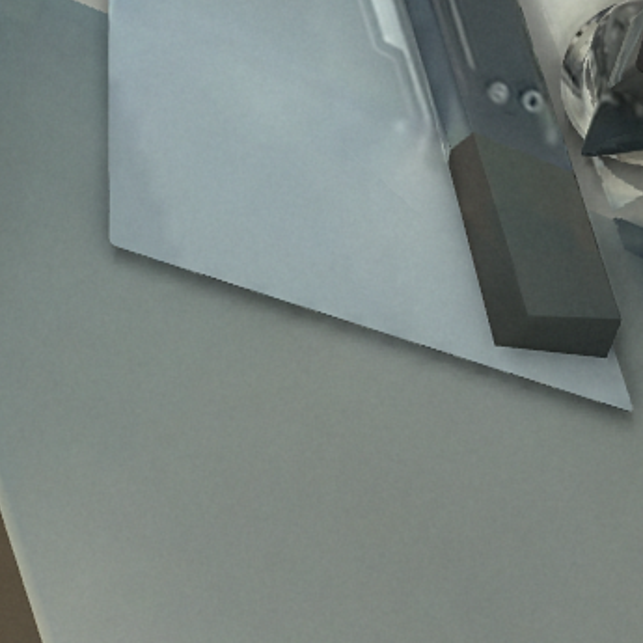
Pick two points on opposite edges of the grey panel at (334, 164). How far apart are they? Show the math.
Real span ≈ 19.6 cm
Edges: (109, 237), (549, 96)
Span in pixels = √((549 - 109)² + (237 - 96)²) = 462 px
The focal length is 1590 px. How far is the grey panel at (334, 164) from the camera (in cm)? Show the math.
Distance = focal length × real span / span in pixels = 1590 × 19.6 / 462 = 67.5 cm
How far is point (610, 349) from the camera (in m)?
0.67
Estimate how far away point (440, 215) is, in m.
0.68
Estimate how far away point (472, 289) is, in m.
0.67
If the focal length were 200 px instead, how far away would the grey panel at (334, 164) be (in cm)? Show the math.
Distance = focal length × real span / span in pixels = 200 × 19.6 / 462 = 8.5 cm
